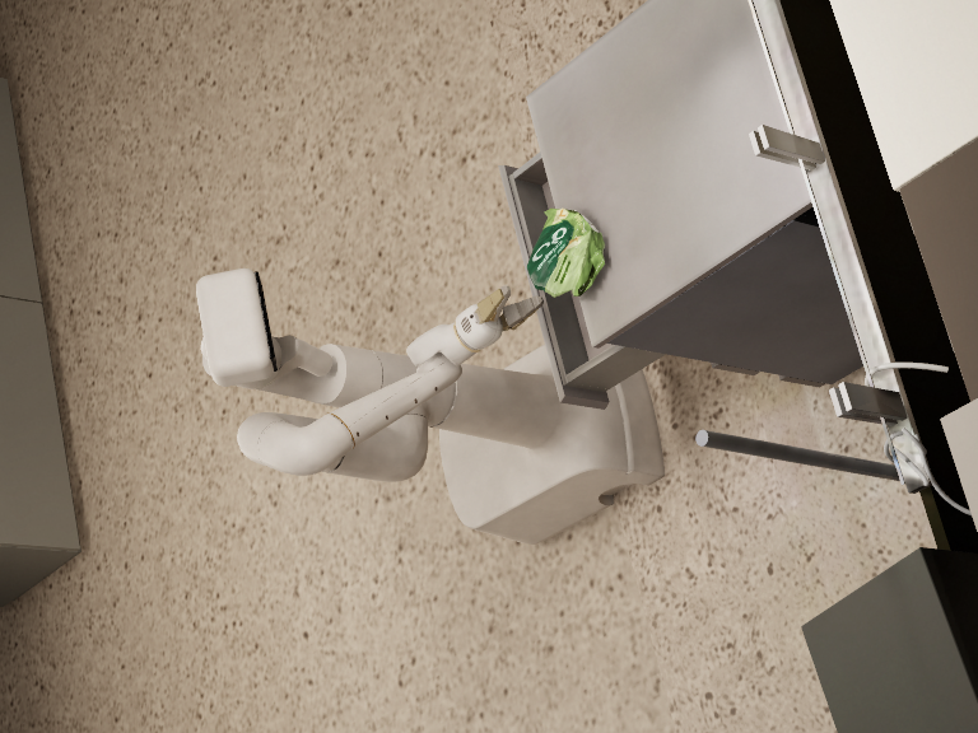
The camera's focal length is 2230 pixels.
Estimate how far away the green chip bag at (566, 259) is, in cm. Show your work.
Physical size ≈ 17.7 cm
Edge pixels: (554, 297), (582, 215)
Size in the image = √((582 - 554)² + (297 - 215)²) = 87 px
Depth = focal length · physical size / size in the image = 2230 · 17.7 / 87 = 453.7 cm
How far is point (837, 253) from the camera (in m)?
4.04
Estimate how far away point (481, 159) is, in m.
6.01
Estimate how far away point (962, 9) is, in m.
3.52
